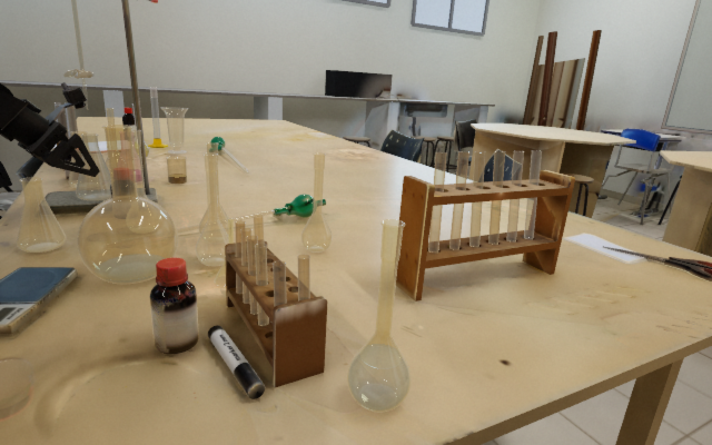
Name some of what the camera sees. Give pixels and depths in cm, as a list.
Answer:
- grey retort stand [126, 11]: 85.6 cm
- large round glass flask [108, 230]: 56.3 cm
- clear volumetric flask [375, 389]: 38.3 cm
- tall wooden test tube rack [550, 185]: 69.3 cm
- bottle [171, 308]: 44.5 cm

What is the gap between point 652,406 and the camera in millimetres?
856

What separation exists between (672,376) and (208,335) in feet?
2.854

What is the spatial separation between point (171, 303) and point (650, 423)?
0.938m

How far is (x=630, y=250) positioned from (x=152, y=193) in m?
1.033

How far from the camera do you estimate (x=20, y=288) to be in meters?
0.546

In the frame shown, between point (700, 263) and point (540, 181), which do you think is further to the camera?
point (700, 263)

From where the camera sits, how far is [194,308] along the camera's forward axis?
465 millimetres

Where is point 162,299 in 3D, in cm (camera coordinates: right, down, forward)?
(-19.8, 7.9, 44.2)

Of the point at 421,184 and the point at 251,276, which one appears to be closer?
the point at 251,276

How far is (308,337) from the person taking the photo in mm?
426

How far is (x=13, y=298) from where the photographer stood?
1.715 feet

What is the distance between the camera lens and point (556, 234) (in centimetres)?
71.2

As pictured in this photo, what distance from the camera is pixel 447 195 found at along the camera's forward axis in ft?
1.913

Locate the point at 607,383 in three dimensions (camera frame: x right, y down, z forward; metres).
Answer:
(0.277, 0.177, 0.475)

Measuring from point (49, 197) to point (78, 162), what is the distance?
14.8 centimetres

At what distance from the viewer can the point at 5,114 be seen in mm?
677

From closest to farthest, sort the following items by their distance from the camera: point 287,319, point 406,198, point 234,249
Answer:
point 287,319 < point 234,249 < point 406,198
